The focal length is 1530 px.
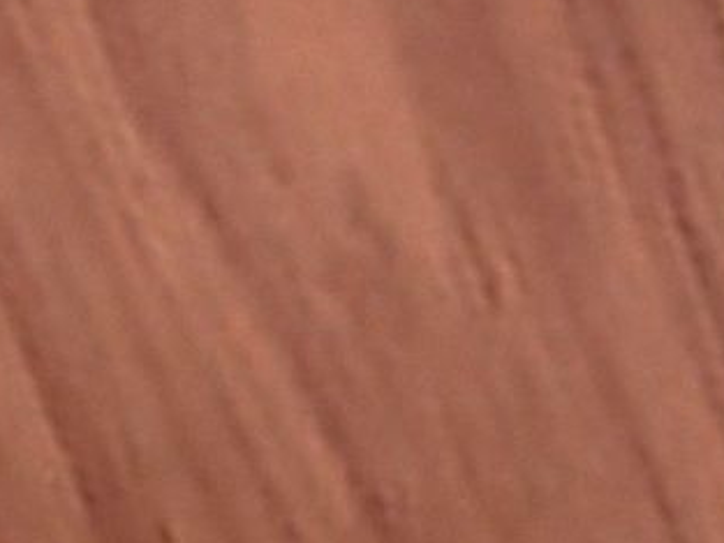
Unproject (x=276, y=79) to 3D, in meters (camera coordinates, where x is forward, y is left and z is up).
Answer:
(0.160, 0.009, 0.020)

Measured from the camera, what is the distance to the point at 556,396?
0.16 m

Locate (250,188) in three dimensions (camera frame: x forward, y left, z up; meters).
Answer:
(0.161, 0.012, 0.009)

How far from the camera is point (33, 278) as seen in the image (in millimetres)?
162

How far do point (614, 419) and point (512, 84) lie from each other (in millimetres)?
37

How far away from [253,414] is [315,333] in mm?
11

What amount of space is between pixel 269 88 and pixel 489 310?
0.107ft

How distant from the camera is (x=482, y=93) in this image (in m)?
0.16

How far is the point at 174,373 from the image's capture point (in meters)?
0.16

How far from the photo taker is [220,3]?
16.0cm

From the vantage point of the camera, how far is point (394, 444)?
16.2 cm

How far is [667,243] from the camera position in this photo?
0.16 meters

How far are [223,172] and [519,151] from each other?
0.102 feet

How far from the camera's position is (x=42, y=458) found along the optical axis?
0.16m

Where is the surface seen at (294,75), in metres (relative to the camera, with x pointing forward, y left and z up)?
(0.160, 0.007, 0.021)

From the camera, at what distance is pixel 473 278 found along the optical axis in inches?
6.32
